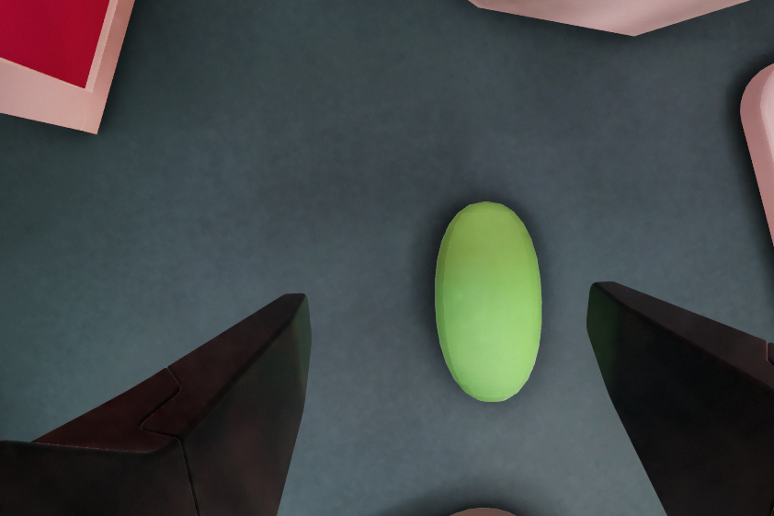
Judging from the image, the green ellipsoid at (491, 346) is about sixty-one millimetres long.
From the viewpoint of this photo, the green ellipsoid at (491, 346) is one hundred sixty-nine millimetres away.
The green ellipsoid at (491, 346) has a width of thirty-two millimetres.
